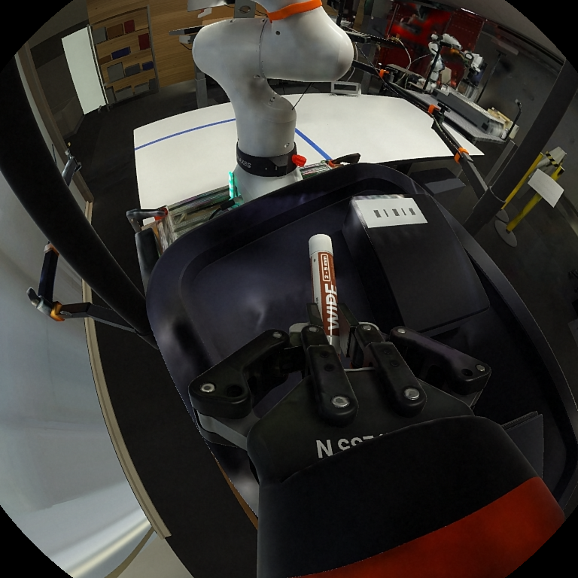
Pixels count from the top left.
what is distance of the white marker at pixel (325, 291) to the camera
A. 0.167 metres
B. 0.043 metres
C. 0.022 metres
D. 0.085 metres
A
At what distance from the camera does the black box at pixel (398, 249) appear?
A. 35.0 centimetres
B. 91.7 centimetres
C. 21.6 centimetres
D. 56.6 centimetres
C
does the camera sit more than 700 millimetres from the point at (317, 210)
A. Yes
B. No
B
